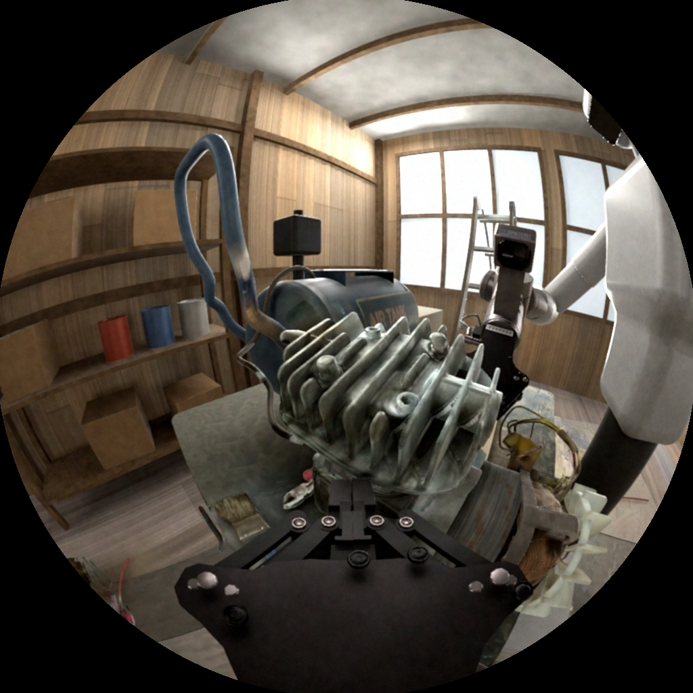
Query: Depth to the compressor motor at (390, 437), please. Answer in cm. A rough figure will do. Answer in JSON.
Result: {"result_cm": 10}
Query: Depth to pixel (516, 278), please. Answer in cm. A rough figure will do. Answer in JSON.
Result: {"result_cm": 22}
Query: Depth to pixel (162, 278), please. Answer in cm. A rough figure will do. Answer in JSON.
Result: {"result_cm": 112}
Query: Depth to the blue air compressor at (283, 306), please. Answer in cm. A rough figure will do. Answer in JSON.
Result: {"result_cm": 35}
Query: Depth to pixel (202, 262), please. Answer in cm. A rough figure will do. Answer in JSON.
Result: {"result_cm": 34}
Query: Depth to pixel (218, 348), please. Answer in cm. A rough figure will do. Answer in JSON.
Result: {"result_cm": 154}
